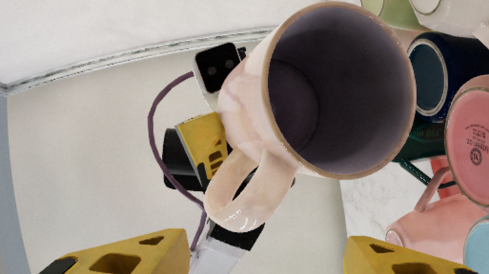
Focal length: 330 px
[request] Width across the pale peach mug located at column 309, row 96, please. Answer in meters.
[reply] 0.068m
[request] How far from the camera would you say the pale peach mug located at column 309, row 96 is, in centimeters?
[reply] 25.5cm
